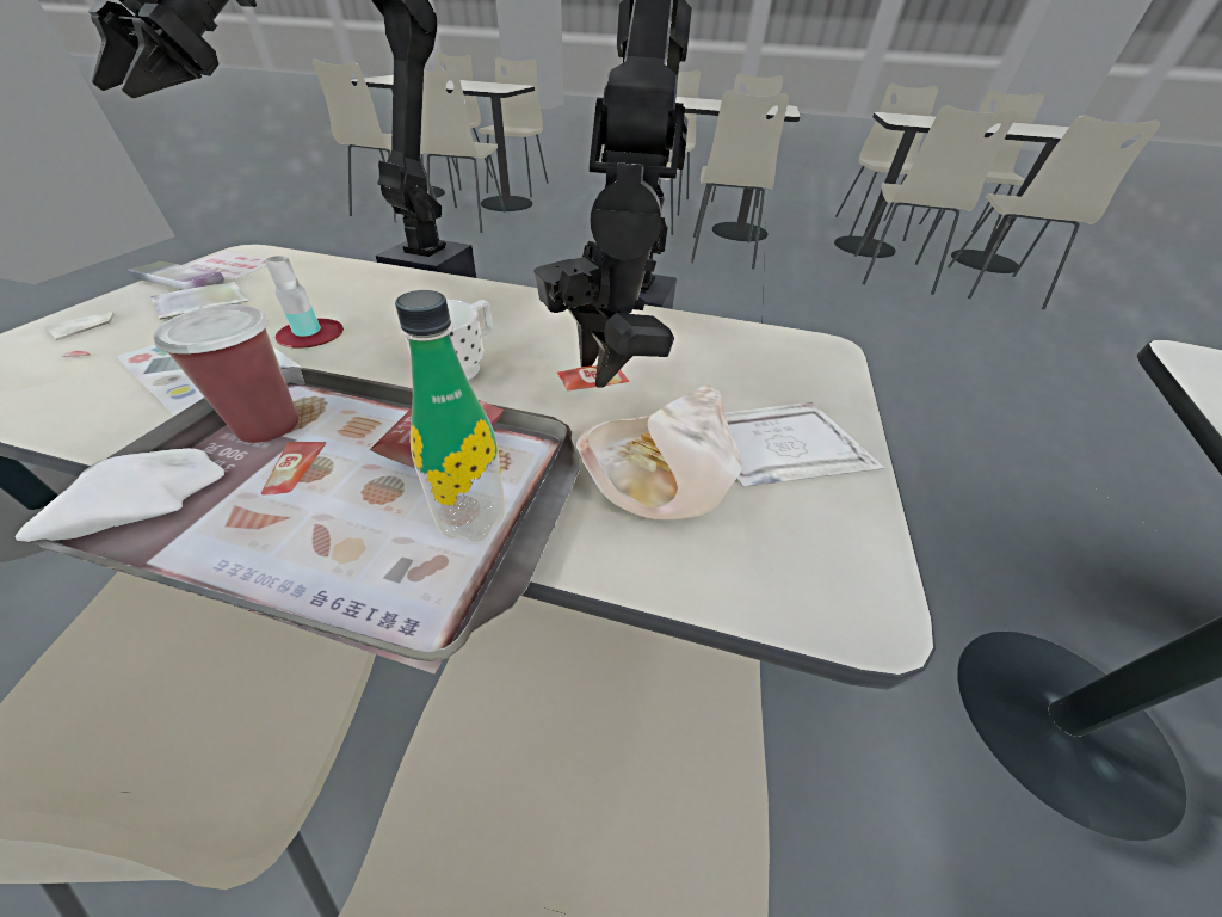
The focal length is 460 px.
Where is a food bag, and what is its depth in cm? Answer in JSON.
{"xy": [695, 484], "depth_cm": 41.8}
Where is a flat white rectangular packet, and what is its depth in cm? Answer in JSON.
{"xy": [812, 435], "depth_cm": 55.7}
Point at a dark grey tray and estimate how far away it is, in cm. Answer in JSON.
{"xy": [516, 555], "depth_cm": 38.5}
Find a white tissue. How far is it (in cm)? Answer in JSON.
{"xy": [173, 479], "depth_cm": 42.3}
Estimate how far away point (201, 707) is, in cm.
59.7
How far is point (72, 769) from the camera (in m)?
0.546
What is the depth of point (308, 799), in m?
0.534
